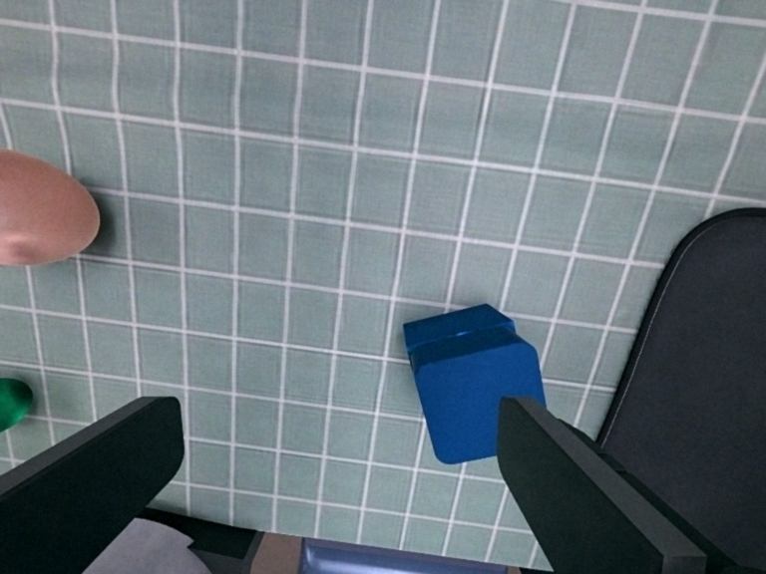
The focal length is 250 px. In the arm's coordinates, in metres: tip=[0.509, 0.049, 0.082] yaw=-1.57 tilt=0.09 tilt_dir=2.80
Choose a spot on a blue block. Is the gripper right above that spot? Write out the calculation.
Blue block: pixel (453, 385)
Spot straight below the gripper: (371, 309)
Gap right in the picture ≈ 0.045 m
Gap up in the picture ≈ -0.021 m
Picture right, in the arm's axes = (cos(yaw), sin(yaw)) = (cos(-1.57), sin(-1.57)) = (0.001, -1.000)
Picture up, in the arm's axes = (-sin(yaw), cos(yaw)) = (1.000, 0.001)
Move = gap right · picture right + gap up · picture up = 0.045 · (0.001, -1.000) + (-0.021) · (1.000, 0.001) = (-0.021, -0.045) m
Target = tip + move = (0.509, 0.049) + (-0.021, -0.045) = (0.488, 0.004) m
Length of the move = √((-0.021)² + (-0.045)²) = 0.050 m
Lined up (within 0.02 m)? 0.050 ≥ 0.02, so no
